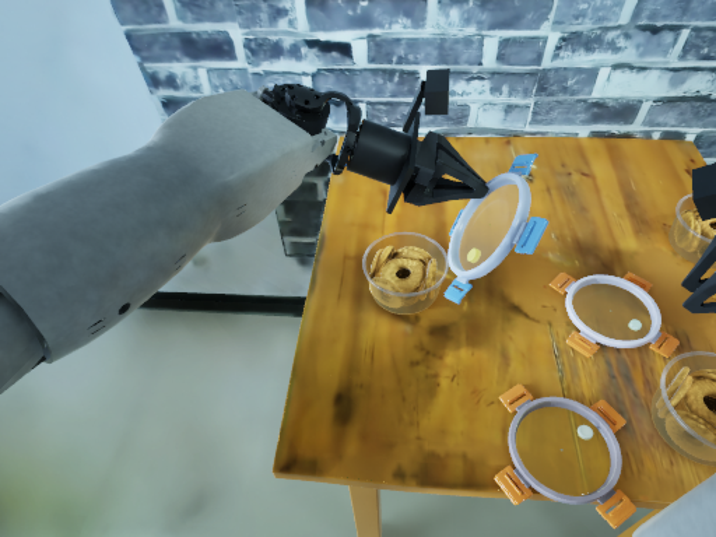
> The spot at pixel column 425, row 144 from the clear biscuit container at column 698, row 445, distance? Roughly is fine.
They're about 17 inches apart.
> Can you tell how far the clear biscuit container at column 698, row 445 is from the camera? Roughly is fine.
It's roughly 20 inches from the lens.
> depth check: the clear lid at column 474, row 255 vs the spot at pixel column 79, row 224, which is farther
Probably the clear lid at column 474, row 255.
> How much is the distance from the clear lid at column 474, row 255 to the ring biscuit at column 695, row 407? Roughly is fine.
Roughly 11 inches in a straight line.
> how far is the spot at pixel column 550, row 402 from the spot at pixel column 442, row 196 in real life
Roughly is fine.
Close to 11 inches.
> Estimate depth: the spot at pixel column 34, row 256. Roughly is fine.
11 inches.
